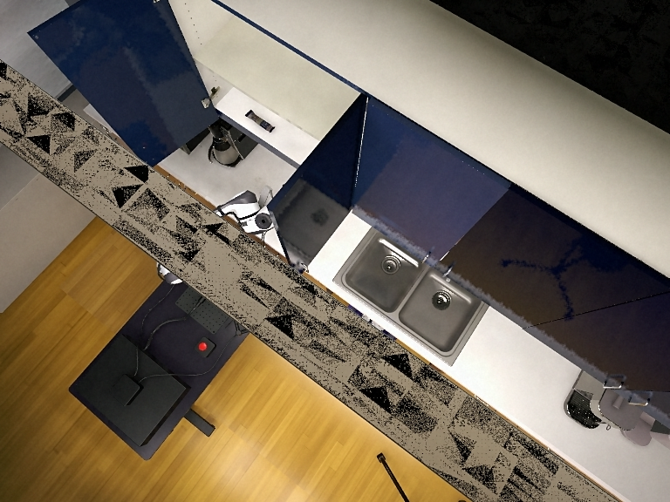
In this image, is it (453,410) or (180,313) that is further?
(180,313)

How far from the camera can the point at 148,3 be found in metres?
1.392

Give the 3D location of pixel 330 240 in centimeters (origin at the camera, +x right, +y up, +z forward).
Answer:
(-2.9, 6.1, 251.6)

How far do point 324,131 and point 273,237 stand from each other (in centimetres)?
103.3

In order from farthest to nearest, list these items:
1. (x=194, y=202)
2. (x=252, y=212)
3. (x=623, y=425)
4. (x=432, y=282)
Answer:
(x=432, y=282) → (x=623, y=425) → (x=252, y=212) → (x=194, y=202)

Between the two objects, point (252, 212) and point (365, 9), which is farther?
point (252, 212)

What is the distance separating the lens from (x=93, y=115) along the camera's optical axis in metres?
2.748

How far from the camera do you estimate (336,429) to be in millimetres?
3009

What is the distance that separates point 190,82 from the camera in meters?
1.782

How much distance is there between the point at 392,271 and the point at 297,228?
1.376m

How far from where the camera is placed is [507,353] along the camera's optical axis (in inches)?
91.99

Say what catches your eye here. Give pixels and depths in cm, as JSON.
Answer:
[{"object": "coffee carafe", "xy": [222, 155], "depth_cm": 255.4}, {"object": "closed cupboard door", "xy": [449, 198], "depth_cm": 130.5}, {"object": "open cupboard door", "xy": [174, 103], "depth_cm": 180.4}]

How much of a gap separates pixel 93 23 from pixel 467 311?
2.255m

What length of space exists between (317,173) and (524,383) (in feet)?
5.975

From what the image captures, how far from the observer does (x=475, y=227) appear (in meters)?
1.357

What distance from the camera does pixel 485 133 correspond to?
1.013 m

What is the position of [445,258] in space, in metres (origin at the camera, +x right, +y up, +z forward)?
(0.455, -0.031, 1.708)

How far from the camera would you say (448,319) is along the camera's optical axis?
2.514 meters
